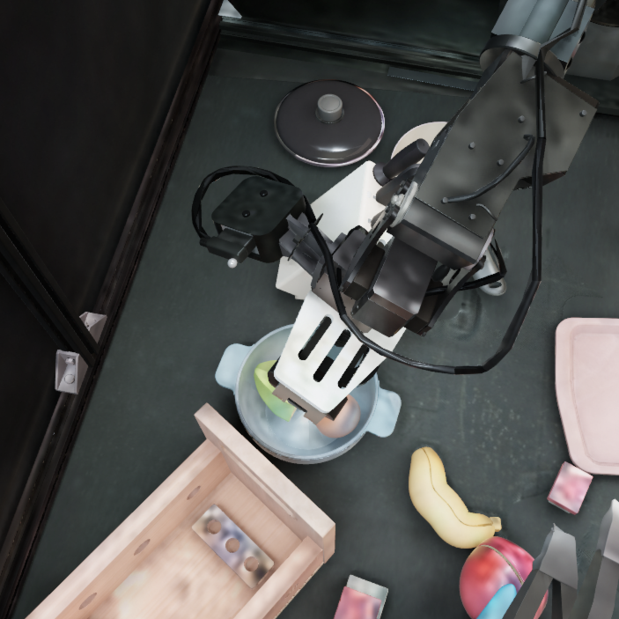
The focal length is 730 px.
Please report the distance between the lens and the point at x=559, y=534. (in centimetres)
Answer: 42.2 centimetres.
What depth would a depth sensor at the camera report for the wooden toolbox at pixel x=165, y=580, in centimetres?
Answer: 59.0 centimetres.
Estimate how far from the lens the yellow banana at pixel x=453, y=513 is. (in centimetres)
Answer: 58.6 centimetres.
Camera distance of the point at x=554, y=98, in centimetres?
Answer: 37.4 centimetres.
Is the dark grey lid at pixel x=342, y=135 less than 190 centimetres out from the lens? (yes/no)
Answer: Yes.
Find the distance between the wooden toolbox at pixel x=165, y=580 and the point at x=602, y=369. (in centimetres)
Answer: 42.3 centimetres.
